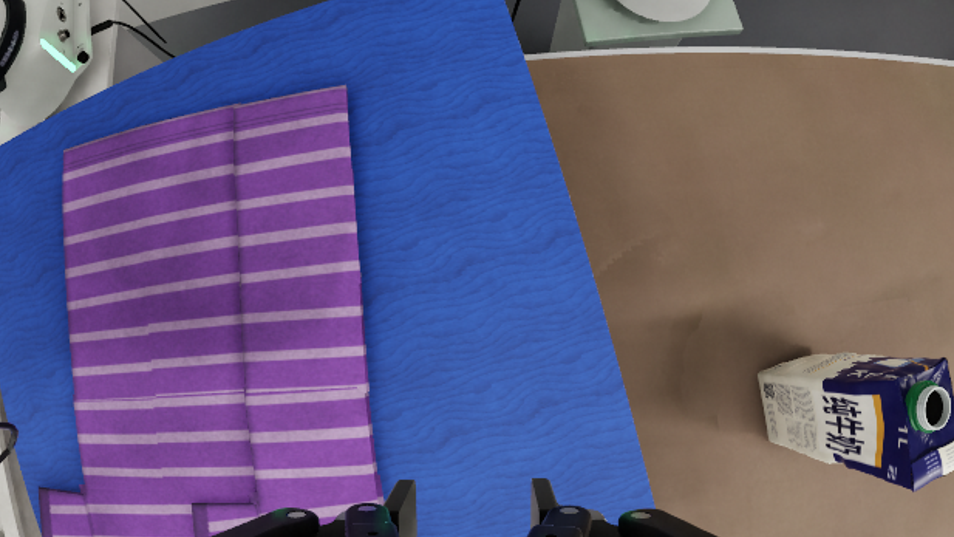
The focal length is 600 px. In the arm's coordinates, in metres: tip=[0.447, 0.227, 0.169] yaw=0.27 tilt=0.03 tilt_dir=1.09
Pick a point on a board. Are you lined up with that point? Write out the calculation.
Board: pixel (535, 355)
Spot straight below the gripper: (476, 418)
Error right in the image ≈ 0.039 m
Error up in the image ≈ 0.043 m
Image right, in the arm's axes = (cos(yaw), sin(yaw)) = (cos(0.27), sin(0.27)) = (0.964, 0.267)
Image up, in the arm's axes = (-sin(yaw), cos(yaw)) = (-0.267, 0.964)
Move = error right × image right + error up × image up = 0.039 × (0.964, 0.267) + 0.043 × (-0.267, 0.964) = (0.026, 0.052) m
Goal = tip + move = (0.447, 0.227) + (0.026, 0.052) = (0.473, 0.279) m
Distance to move = √(0.026² + 0.052²) = 0.058 m
Lined up (within 0.02 m)? 0.058 ≥ 0.02, so no
